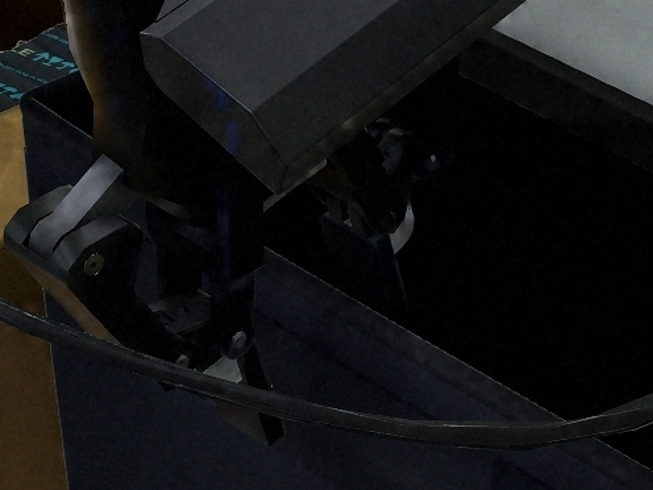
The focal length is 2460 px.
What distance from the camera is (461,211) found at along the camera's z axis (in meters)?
0.946

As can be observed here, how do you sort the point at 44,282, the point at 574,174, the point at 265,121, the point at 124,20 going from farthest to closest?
1. the point at 574,174
2. the point at 44,282
3. the point at 124,20
4. the point at 265,121

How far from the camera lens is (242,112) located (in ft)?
1.619

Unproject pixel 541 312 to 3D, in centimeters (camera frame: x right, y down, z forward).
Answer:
(8.8, 2.8, 100.9)

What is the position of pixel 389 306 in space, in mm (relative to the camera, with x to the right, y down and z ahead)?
(17, 17, 682)

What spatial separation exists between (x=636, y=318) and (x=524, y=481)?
1.403ft

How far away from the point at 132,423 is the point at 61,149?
0.096 metres

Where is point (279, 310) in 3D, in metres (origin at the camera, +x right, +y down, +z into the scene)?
(-0.013, 0.019, 0.700)

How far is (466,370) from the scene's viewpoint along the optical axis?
0.646 metres

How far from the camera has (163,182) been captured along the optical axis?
23.78 inches

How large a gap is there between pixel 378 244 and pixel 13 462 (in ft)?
1.052

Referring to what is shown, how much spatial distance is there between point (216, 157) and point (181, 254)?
0.038m

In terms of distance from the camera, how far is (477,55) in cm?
74.4

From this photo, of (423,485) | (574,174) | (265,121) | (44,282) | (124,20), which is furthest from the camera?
(574,174)

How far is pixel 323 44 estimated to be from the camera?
0.501 m

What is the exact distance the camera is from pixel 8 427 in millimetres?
937

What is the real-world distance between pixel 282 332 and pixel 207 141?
0.107 metres

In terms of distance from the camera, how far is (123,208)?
60.5cm

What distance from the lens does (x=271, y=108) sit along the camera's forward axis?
493mm

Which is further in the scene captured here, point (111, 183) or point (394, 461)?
point (394, 461)

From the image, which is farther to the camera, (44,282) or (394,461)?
(394,461)

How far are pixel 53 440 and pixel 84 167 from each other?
0.227m

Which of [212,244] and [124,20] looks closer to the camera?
[124,20]
